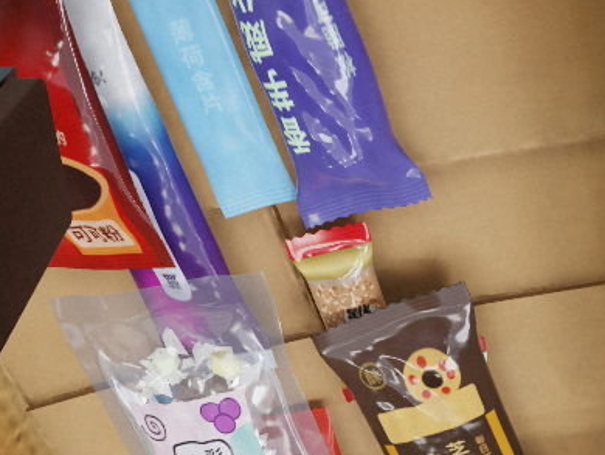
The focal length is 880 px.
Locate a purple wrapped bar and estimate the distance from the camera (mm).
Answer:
(323,135), 247 mm

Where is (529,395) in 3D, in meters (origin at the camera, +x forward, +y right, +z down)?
(0.313, 0.082, 0.061)

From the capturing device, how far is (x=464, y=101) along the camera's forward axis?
252mm

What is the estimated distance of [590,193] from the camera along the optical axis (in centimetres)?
27.0

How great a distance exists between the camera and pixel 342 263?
11.08 inches

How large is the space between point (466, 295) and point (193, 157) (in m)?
0.096

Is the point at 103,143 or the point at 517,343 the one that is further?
the point at 517,343

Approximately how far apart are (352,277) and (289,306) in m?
0.038

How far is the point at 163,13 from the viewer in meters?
0.249

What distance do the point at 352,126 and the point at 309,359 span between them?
10.6 cm

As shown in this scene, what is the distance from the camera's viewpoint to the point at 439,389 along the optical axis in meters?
0.286

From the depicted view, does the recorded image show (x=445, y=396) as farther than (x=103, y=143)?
Yes

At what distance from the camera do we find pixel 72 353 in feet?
1.087

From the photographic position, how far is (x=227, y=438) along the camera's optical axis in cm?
30.1

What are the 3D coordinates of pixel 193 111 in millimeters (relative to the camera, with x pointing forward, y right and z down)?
(264, -32, -34)

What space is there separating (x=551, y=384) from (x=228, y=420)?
11.5cm

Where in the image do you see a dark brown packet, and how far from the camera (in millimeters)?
(428, 395), 288 millimeters

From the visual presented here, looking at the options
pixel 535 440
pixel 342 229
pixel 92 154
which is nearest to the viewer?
pixel 92 154

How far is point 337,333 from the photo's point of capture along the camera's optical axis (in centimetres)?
28.5
